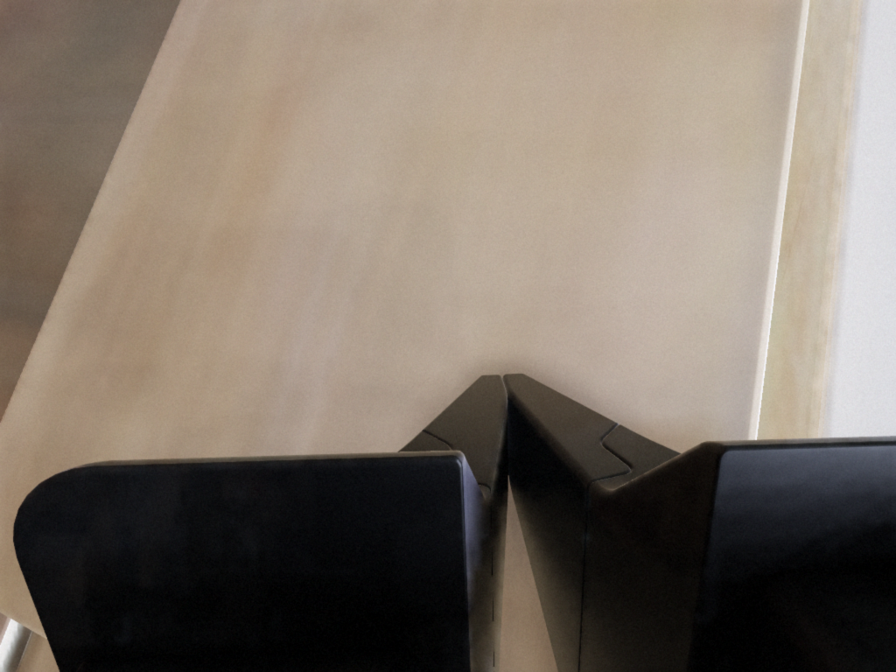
### Operator question: how far should I jog the arm left/right and up/down to center on the point at 832,80?
Correction is 14.0 centimeters right and 7.2 centimeters up.

### Identify whether the point at 127,17 is left or right of the gripper in the image.
Pretty sure it's left.

### Per the end effector's camera, does it need to go up or down to point at the point at 127,17?
Go up to aim at the point at 127,17.

### Quick one: depth of the point at 53,399?
Looks like 15.7 centimeters.

